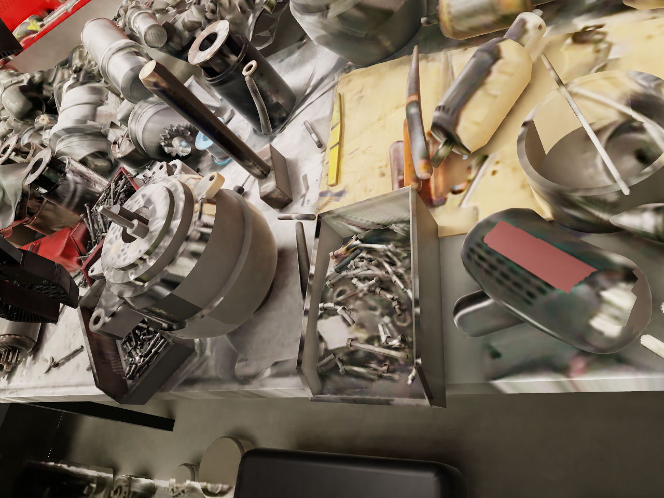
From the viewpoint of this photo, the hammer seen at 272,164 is 58.2 cm away.
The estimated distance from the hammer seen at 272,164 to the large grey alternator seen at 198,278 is 21.2 cm.
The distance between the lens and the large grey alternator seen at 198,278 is 41.8 cm.
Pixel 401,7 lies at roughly 53.8 cm from the camera.
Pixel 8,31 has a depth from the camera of 37.0 cm.
